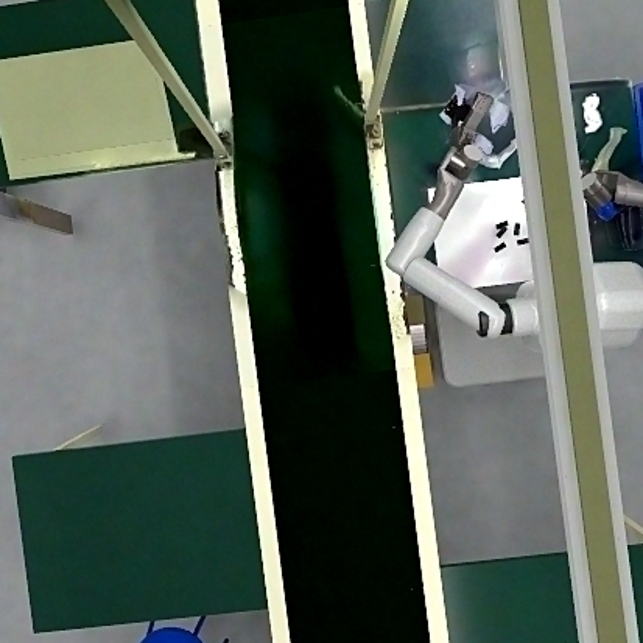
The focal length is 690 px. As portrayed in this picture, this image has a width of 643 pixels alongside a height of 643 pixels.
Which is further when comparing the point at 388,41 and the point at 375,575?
the point at 375,575

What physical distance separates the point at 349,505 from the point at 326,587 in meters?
0.284

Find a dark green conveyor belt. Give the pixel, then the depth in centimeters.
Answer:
(296,78), 226.3 centimeters

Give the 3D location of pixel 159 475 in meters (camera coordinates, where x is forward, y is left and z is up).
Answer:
(2.300, 0.540, -0.513)

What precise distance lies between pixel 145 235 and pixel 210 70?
0.980 m

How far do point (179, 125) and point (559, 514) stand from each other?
88.35 inches

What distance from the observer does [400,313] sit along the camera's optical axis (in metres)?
2.278

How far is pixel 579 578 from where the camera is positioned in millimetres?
1053

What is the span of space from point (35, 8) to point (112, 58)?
318 mm

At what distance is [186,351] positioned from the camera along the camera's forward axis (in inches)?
119.66

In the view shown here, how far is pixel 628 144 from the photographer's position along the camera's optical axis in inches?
89.00

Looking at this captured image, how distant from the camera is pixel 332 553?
90.81 inches

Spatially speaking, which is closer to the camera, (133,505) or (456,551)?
(133,505)

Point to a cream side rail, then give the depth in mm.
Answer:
(394, 309), 2278 mm

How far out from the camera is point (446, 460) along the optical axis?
3046 millimetres

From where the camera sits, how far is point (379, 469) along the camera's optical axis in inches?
90.46

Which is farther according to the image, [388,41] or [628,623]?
[388,41]

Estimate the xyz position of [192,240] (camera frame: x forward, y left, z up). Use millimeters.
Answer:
(3025, 570, 357)

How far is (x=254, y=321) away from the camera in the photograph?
2286 mm
